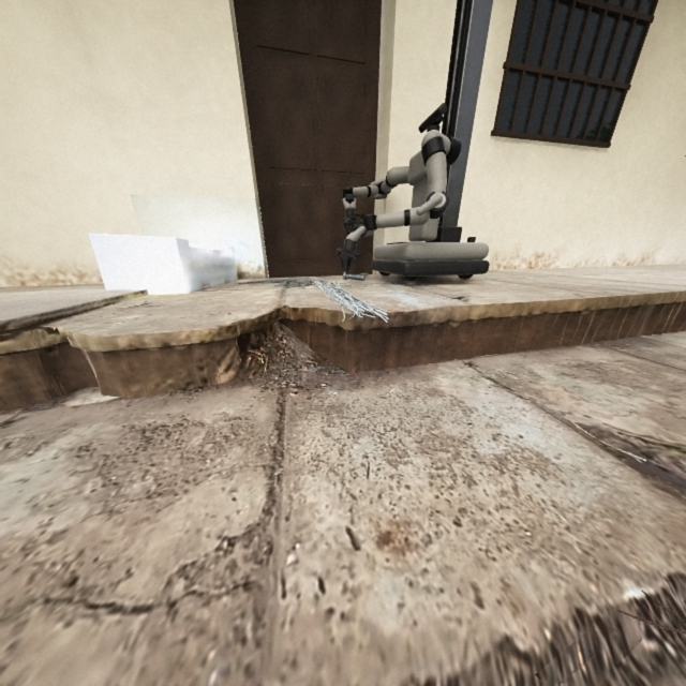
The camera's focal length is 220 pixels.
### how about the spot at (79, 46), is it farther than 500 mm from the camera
Yep

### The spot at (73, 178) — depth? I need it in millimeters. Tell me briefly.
That's 1236 mm.

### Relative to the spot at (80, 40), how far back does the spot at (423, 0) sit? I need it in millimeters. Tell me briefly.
215 mm.

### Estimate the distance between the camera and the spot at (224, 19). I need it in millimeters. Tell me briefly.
Maybe 1152 mm.

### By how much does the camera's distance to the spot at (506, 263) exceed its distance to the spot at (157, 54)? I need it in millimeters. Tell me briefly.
It's 887 mm farther away.

